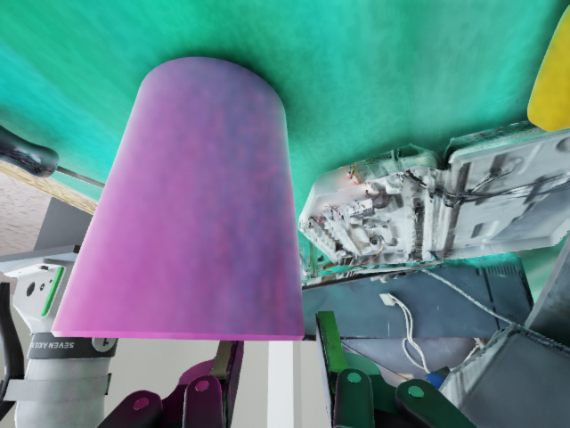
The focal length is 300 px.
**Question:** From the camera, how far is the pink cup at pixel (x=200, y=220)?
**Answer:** roughly 11.3 cm

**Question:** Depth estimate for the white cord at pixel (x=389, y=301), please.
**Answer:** roughly 52.9 cm

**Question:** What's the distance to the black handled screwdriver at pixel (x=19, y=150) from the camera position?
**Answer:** roughly 20.3 cm

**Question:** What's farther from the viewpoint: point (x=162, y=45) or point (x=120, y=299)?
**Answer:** point (x=162, y=45)

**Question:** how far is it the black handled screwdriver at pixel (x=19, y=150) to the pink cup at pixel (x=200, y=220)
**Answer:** roughly 17.9 cm

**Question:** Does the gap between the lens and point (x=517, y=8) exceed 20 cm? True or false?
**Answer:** false

